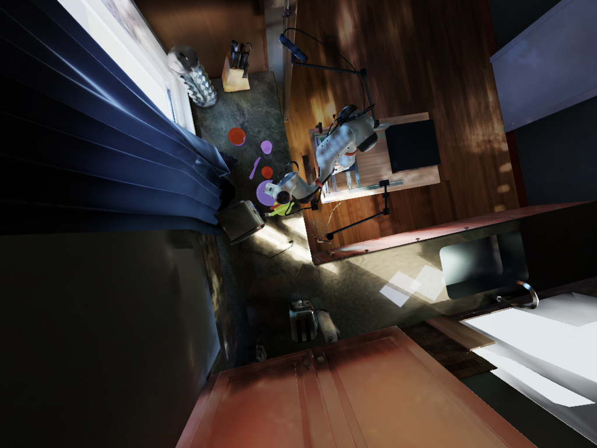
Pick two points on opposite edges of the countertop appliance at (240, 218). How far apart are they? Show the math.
Real size ≈ 20.3 cm
Edges: (232, 204), (250, 235)
Size in the image = √((250 - 232)² + (235 - 204)²) = 36 px
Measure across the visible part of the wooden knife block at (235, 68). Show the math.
Real size ≈ 31.8 cm
Edges: (235, 90), (237, 42)
Size in the image = √((237 - 235)² + (90 - 42)²) = 48 px
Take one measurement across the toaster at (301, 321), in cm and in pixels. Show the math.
Real size ≈ 15.8 cm
Edges: (290, 322), (314, 320)
Size in the image = √((314 - 290)² + (322 - 320)²) = 24 px
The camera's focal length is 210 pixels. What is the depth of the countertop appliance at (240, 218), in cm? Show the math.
Depth = focal length · real size / size in the image = 210 · 20.3 / 36 = 118.4 cm
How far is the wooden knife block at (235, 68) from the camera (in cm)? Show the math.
Depth = focal length · real size / size in the image = 210 · 31.8 / 48 = 139.1 cm
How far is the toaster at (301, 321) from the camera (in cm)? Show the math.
Depth = focal length · real size / size in the image = 210 · 15.8 / 24 = 138.2 cm
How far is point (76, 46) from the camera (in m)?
0.498
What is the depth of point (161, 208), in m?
0.774
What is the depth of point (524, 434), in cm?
79.2
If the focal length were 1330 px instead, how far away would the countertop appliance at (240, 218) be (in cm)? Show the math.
Depth = focal length · real size / size in the image = 1330 · 20.3 / 36 = 750.0 cm
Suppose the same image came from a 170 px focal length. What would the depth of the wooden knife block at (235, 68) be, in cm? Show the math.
Depth = focal length · real size / size in the image = 170 · 31.8 / 48 = 112.6 cm
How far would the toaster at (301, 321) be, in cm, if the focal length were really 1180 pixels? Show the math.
Depth = focal length · real size / size in the image = 1180 · 15.8 / 24 = 776.8 cm
